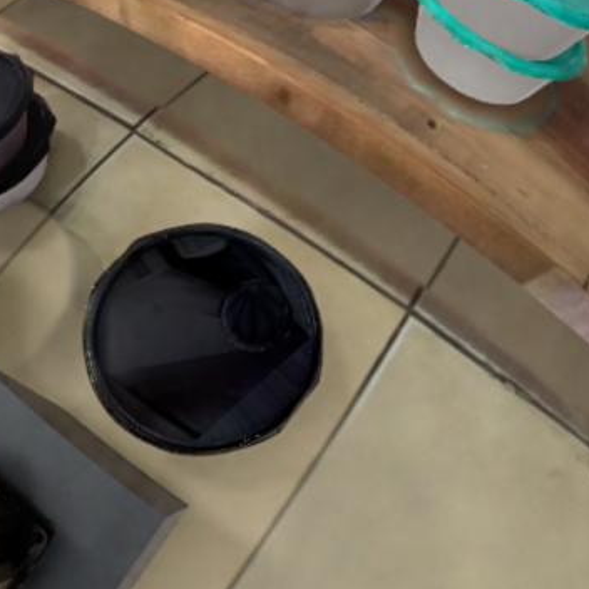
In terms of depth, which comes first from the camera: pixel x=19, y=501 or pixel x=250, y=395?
pixel x=19, y=501
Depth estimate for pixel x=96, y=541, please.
8.4 inches
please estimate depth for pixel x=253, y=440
13.8 inches
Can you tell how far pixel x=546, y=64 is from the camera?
12.0 inches
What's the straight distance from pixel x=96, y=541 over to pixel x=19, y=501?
1.8 inches
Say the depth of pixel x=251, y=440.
13.8 inches
